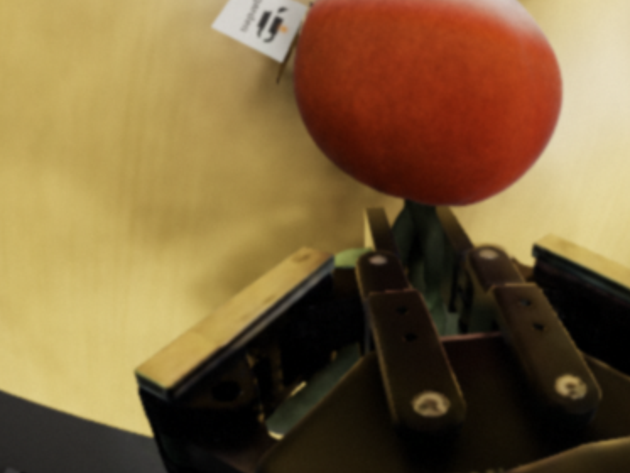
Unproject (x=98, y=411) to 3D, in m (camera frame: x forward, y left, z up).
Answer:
(0.264, 0.131, -0.108)

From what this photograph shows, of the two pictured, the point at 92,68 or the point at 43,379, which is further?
the point at 43,379

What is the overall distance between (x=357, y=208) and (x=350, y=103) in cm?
9.3

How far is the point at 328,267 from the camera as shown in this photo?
0.12m

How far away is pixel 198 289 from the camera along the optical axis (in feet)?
0.74

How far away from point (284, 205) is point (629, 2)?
179 mm

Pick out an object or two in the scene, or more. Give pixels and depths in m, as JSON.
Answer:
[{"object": "red toy vegetable", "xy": [460, 86], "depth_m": 0.103}]

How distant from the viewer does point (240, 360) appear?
0.305ft

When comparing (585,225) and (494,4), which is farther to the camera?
(585,225)

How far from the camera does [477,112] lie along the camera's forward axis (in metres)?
0.10

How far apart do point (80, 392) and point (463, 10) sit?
0.28 metres

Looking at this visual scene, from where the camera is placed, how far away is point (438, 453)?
0.07 m

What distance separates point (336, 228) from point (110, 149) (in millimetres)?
105

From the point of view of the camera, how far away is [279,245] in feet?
0.70

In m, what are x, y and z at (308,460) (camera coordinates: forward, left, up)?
(0.073, 0.001, -0.036)

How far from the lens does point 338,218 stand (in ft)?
0.68

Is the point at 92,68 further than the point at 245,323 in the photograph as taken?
Yes

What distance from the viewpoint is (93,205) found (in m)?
0.21
